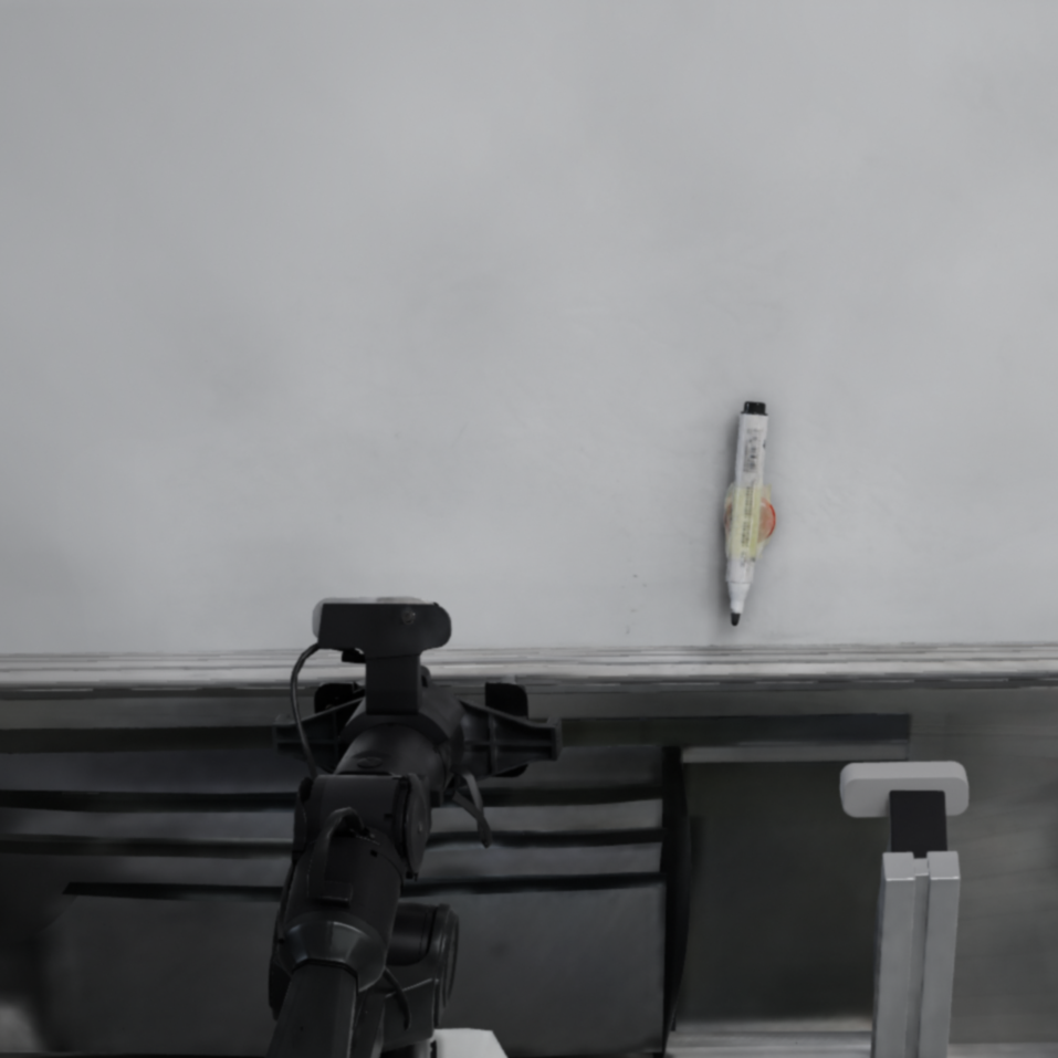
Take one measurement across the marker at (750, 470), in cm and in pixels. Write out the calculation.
Physical span ~ 10.6 cm
Opposite edges: (750, 401), (750, 583)
Span in the image = 583 - 401 = 182 px
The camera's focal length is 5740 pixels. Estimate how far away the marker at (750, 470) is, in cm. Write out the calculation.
Depth = focal length * physical span / span in the image = 5740 * 10.6 / 182 = 334.3 cm
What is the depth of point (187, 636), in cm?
335.5
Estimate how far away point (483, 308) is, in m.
3.353
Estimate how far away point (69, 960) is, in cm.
357.6
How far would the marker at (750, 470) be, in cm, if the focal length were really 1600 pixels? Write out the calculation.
Depth = focal length * physical span / span in the image = 1600 * 10.6 / 182 = 93.2 cm
